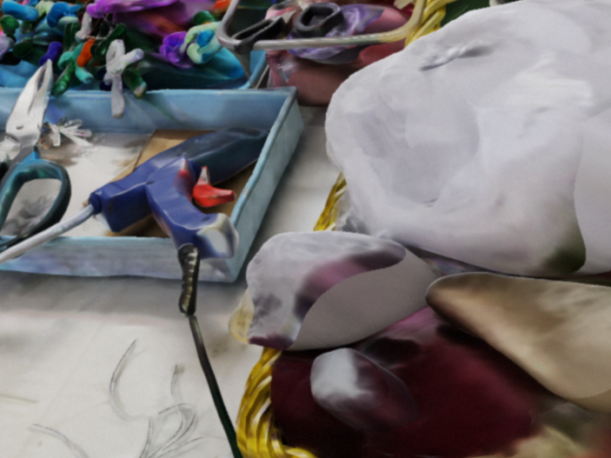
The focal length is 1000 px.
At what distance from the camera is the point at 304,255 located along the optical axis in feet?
1.33

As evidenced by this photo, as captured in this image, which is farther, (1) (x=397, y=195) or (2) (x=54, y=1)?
(2) (x=54, y=1)

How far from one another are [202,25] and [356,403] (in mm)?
374

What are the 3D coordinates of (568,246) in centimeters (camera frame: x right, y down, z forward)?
(10.6, 0.7, 40.1)

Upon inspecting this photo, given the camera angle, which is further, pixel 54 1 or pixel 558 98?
pixel 54 1

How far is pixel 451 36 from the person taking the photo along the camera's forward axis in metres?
0.46

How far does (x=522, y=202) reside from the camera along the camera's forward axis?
0.40m

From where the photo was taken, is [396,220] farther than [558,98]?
Yes

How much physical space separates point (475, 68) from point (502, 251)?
3.21 inches

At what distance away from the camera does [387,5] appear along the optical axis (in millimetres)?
636

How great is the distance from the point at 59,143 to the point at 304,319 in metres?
0.33

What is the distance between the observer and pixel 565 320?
0.37m

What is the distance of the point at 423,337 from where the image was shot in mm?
400

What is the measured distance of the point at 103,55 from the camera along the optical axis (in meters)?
0.67

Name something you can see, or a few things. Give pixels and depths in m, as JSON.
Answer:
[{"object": "blue glue gun", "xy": [197, 171], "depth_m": 0.587}]

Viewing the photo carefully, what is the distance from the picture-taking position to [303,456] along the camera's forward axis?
37.9 cm

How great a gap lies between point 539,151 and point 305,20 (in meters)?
0.25

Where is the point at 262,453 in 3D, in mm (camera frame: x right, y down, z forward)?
(-16, 86, 383)
